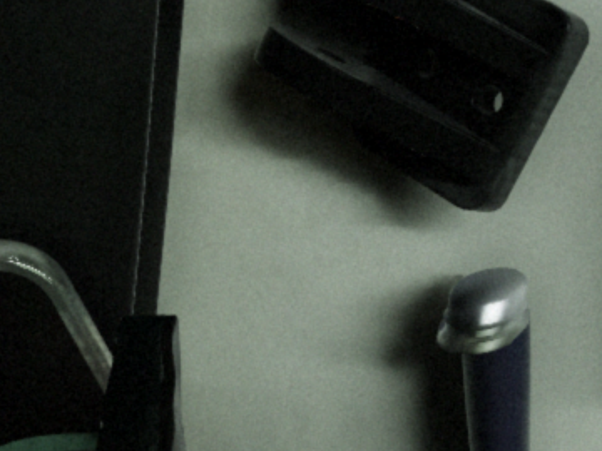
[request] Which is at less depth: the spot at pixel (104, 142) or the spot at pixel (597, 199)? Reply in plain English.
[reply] Of the spot at pixel (104, 142) and the spot at pixel (597, 199), nearest the camera position is the spot at pixel (104, 142).
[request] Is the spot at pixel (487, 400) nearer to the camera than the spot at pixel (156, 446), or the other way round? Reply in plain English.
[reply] Of the spot at pixel (156, 446) and the spot at pixel (487, 400), nearest the camera position is the spot at pixel (156, 446).
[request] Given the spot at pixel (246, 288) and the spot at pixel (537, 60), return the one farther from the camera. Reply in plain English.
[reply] Of the spot at pixel (246, 288) and the spot at pixel (537, 60), the more distant from the viewpoint is the spot at pixel (246, 288).
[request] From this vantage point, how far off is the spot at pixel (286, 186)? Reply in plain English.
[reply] In this image, the depth of the spot at pixel (286, 186) is roughly 10.6 inches.
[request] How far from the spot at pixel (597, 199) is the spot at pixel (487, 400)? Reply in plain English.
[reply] In the real scene, the spot at pixel (487, 400) and the spot at pixel (597, 199) are separated by 1.9 inches, point to point.
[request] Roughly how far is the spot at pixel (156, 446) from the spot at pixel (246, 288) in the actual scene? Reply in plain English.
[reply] As the crow flies, the spot at pixel (156, 446) to the spot at pixel (246, 288) is 5.9 inches.
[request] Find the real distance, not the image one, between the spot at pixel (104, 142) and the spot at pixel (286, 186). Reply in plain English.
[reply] The distance separating the spot at pixel (104, 142) and the spot at pixel (286, 186) is roughly 2.1 inches.
